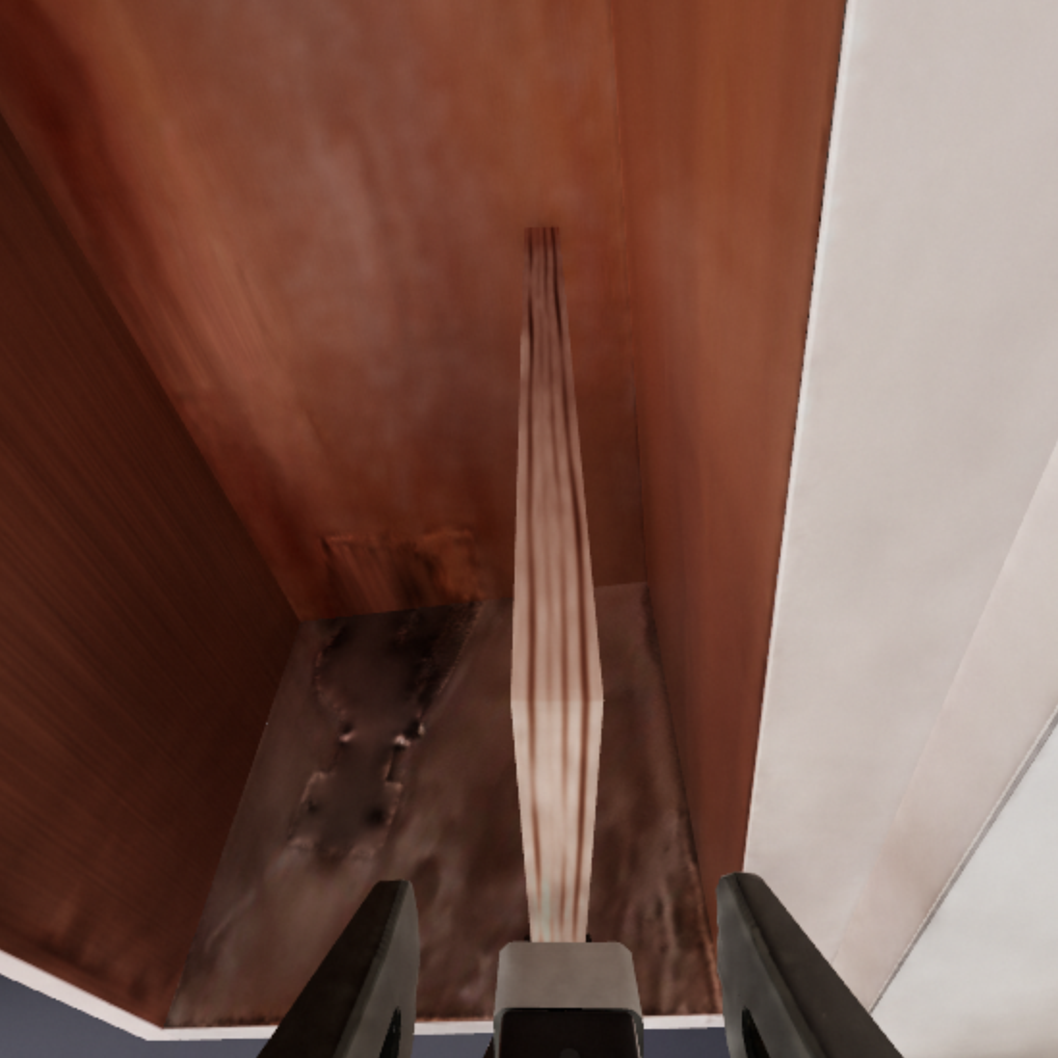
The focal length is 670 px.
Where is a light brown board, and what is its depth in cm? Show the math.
Pixel: (561, 602)
Edges: (514, 583), (591, 583)
Span in pixels = 591 - 514 = 77 px
Physical span ≈ 1.6 cm
Distance = focal length × physical span / span in pixels = 670 × 1.6 / 77 = 13.9 cm
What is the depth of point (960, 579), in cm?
11.7
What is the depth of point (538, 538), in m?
0.151
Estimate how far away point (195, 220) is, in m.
0.344
